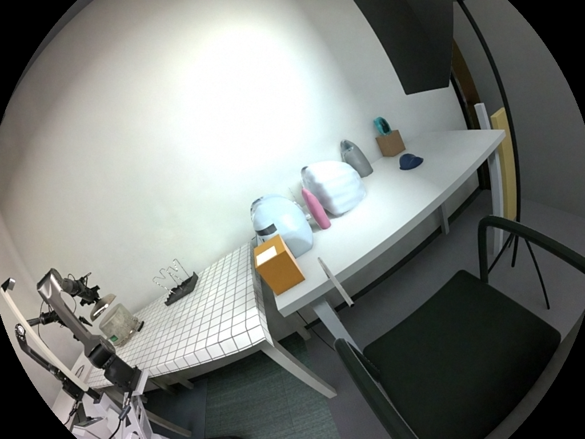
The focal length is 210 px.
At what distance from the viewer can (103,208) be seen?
82.6cm

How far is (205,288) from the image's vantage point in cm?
82.3

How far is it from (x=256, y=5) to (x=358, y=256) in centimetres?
133.5

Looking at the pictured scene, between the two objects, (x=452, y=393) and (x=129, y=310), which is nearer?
(x=452, y=393)

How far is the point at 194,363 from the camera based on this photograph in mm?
470

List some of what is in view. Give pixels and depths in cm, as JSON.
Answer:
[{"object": "carton", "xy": [396, 147], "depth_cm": 99.6}, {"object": "silver pot lid", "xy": [97, 308], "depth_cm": 63.3}, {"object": "white plastic bag", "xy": [343, 191], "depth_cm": 75.3}, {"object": "brown cardboard box", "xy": [269, 264], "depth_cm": 51.4}, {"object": "pink cylinder", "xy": [314, 210], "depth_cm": 72.4}]

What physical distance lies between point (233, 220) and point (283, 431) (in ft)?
3.767

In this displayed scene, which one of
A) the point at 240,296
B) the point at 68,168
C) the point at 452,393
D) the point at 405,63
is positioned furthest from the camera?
the point at 68,168

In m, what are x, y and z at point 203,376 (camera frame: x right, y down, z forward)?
(-0.699, 1.239, 1.242)

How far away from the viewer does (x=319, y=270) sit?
1.812 feet

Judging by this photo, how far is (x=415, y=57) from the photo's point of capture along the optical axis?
36.5 centimetres

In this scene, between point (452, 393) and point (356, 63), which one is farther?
point (356, 63)

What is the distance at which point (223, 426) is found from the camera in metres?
0.799

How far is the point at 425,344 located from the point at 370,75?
1298mm

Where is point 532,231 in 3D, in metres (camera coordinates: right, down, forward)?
(0.552, 0.028, 0.259)

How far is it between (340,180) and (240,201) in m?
0.498

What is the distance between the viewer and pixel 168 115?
813mm

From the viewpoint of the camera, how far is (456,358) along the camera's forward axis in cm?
35.4
